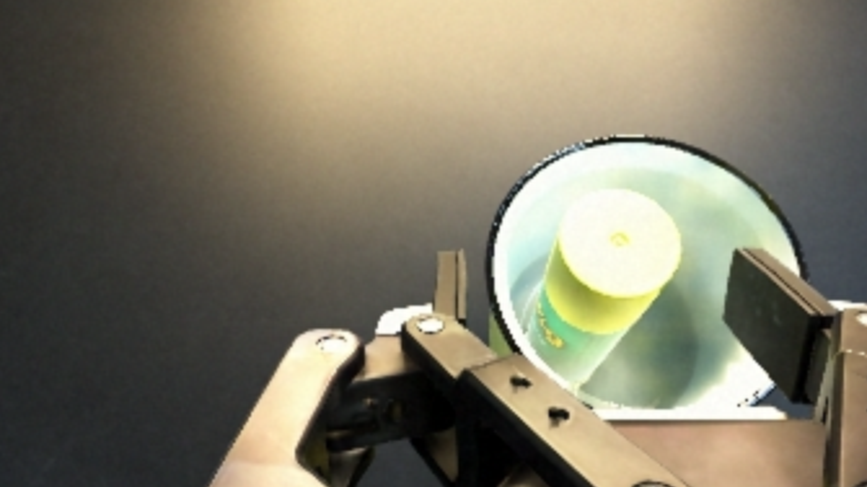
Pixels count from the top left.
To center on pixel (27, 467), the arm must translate left.
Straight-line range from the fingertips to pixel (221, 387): seventeen centimetres.
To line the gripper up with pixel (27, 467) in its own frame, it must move eleven centimetres down.
